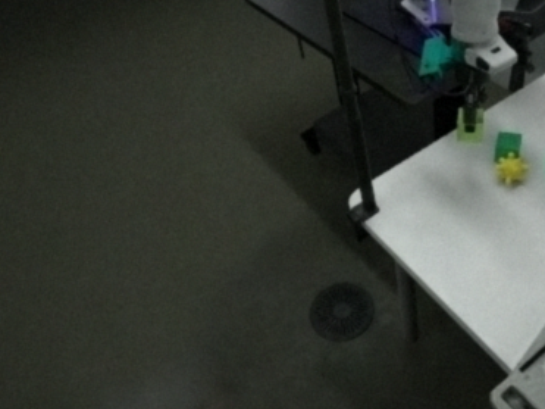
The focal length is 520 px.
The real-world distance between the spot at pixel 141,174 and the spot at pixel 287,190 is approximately 71 cm.
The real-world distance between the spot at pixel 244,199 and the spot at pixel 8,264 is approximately 97 cm.
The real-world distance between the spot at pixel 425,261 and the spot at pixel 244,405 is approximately 85 cm.
